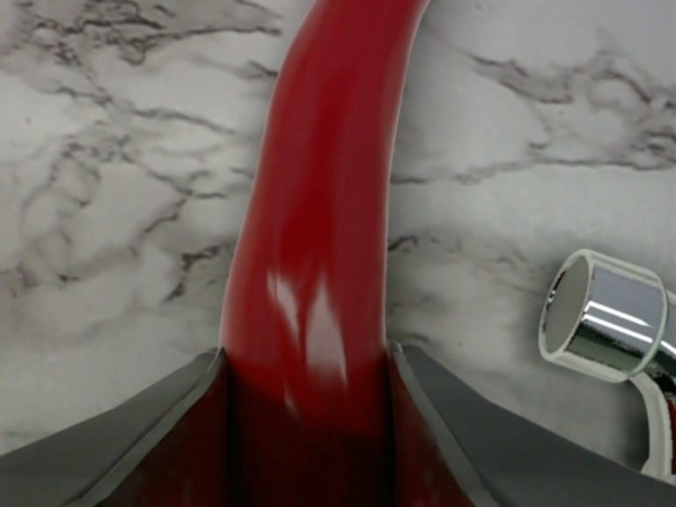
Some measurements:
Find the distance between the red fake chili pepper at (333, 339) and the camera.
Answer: 0.097 meters
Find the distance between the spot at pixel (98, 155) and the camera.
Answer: 0.132 meters
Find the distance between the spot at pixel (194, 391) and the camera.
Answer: 0.085 meters
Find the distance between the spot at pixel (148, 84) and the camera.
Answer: 0.132 meters
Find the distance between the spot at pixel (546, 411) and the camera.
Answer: 0.132 meters
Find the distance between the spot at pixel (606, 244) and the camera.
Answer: 0.132 meters
